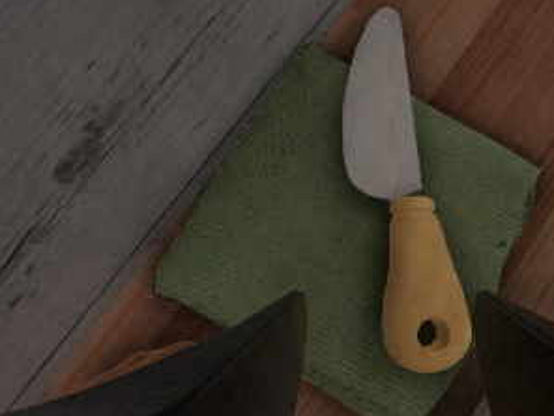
### How far is the surface at (461, 302) away from the toy knife near (373, 169)?
0.051 metres

### the depth at the toy knife near (373, 169)?
0.167 metres

### Which has more distance from the camera: the surface at (266, 248) or the surface at (442, 259)?
The surface at (266, 248)

### If I'm looking through this camera, how far away is the surface at (291, 79)?
0.183 metres

